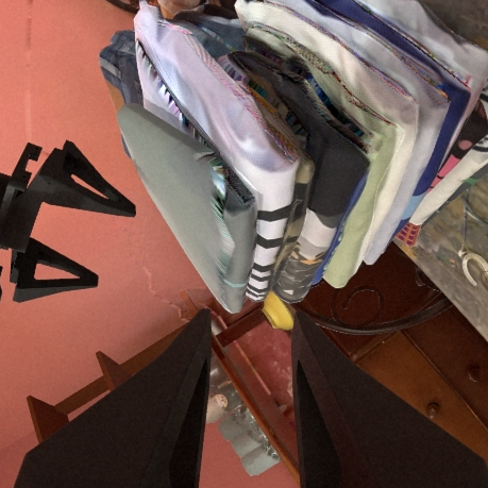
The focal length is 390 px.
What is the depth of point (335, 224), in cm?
26.3
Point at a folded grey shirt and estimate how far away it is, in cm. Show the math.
Location: (222, 256)
Endpoints: (149, 111), (250, 274)
Apparent span = √((250 - 149)² + (274 - 111)²) = 192 px
Real span ≈ 13.2 cm
Depth = focal length · real span / apparent span = 390 · 13.2 / 192 = 26.8 cm
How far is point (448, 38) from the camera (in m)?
0.211
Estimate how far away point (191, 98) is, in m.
0.210
